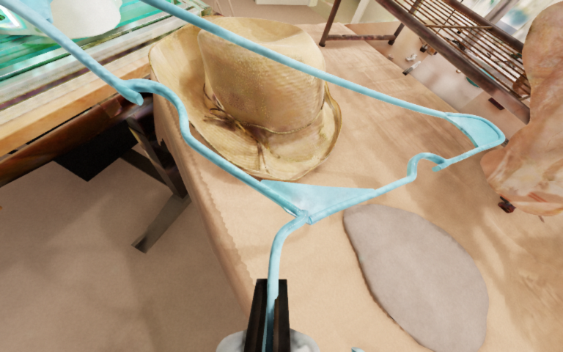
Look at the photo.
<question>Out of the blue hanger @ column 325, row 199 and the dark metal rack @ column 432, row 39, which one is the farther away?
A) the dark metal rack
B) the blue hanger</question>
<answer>A</answer>
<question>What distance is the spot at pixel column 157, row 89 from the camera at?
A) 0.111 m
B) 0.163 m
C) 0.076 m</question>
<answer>A</answer>
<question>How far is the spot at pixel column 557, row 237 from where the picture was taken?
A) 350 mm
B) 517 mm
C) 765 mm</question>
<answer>A</answer>
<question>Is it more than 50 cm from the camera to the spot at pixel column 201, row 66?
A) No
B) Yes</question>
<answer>A</answer>
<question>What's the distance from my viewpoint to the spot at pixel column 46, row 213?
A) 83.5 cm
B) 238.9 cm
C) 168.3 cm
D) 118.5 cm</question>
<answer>A</answer>
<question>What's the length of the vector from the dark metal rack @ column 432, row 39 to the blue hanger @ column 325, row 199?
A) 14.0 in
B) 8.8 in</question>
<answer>A</answer>
